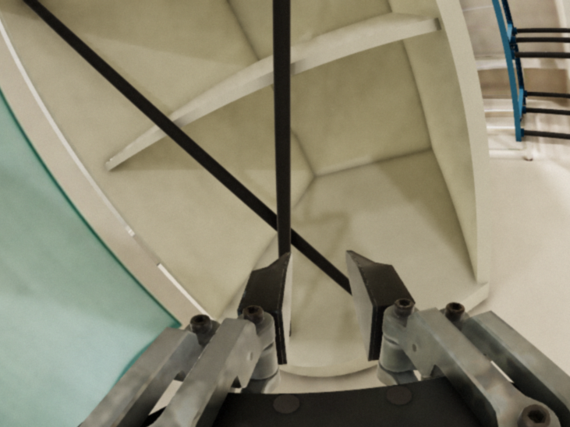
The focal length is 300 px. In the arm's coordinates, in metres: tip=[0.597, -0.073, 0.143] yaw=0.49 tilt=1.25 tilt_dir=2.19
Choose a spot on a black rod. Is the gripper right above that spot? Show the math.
Black rod: at (284, 192)
Spot straight below the gripper: (391, 396)
Offset right in the picture ≈ -0.023 m
Offset up in the picture ≈ 0.080 m
Picture right, in the arm's axes = (cos(yaw), sin(yaw)) = (cos(0.49), sin(0.49)) = (0.882, 0.471)
Picture up, in the arm's axes = (-sin(yaw), cos(yaw)) = (-0.471, 0.882)
Move = offset right * picture right + offset up * picture up = -0.023 * (0.882, 0.471) + 0.080 * (-0.471, 0.882) = (-0.058, 0.060) m
Goal = tip + move = (0.597, -0.073) + (-0.058, 0.060) = (0.539, -0.013) m
Length of the move = sqrt((-0.058)^2 + 0.060^2) = 0.083 m
Lined up (within 0.02 m)? 0.083 >= 0.02, so no
